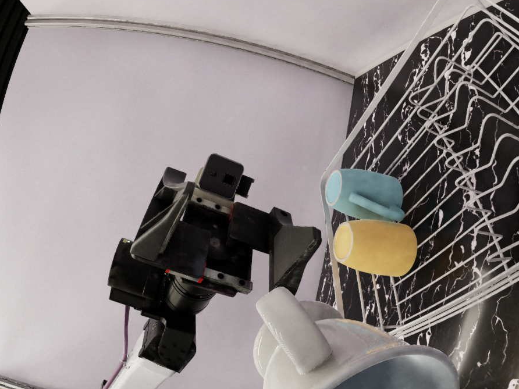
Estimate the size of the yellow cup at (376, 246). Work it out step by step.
True size ≈ 12.3 cm
Edges: (333, 240), (417, 252)
Size in the image = sqrt((417 - 333)^2 + (252 - 240)^2) = 85 px
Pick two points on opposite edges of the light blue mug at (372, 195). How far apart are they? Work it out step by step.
True size ≈ 12.3 cm
Edges: (325, 190), (402, 199)
Size in the image = sqrt((402 - 325)^2 + (199 - 190)^2) = 78 px
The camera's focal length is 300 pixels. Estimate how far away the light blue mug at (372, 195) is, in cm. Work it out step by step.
Depth = focal length * true size / size in the image = 300 * 12.3 / 78 = 47.3 cm
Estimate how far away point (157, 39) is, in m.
0.608
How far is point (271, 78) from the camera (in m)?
0.703
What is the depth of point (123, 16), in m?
0.547
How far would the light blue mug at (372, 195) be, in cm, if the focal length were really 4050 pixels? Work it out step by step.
Depth = focal length * true size / size in the image = 4050 * 12.3 / 78 = 638.7 cm
